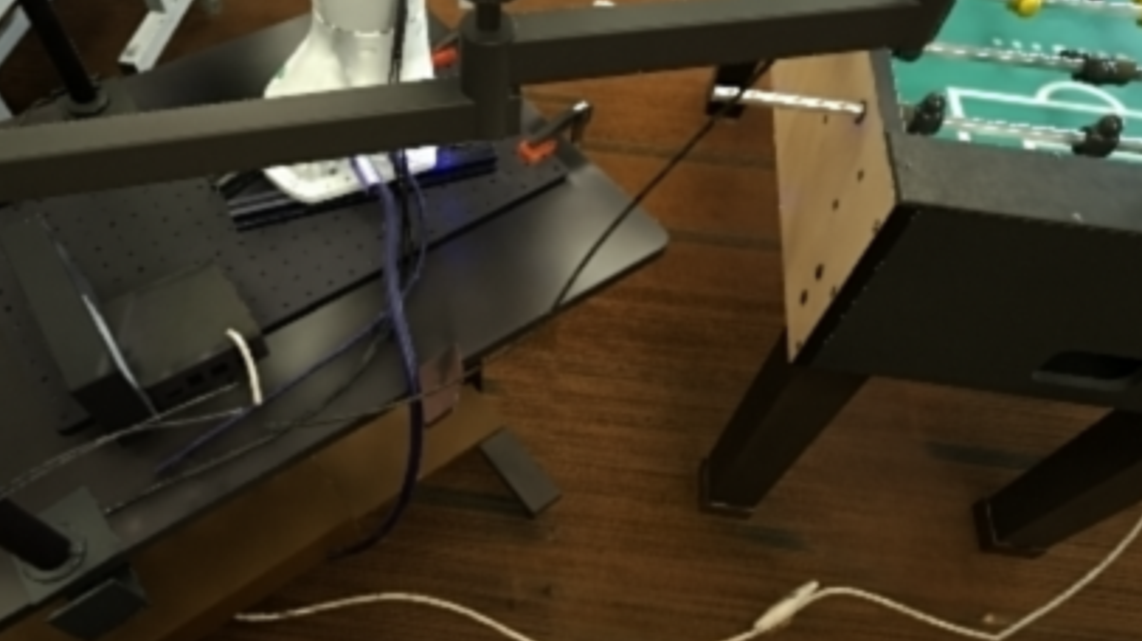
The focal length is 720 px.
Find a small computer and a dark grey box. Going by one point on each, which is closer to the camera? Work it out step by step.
Small computer: at (167, 338), depth ≈ 66.2 cm
Dark grey box: at (57, 299), depth ≈ 60.2 cm
Comparison: 60.2 < 66.2
Closer: dark grey box
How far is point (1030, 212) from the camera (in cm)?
74.1
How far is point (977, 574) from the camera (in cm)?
145.7
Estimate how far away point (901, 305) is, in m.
0.869
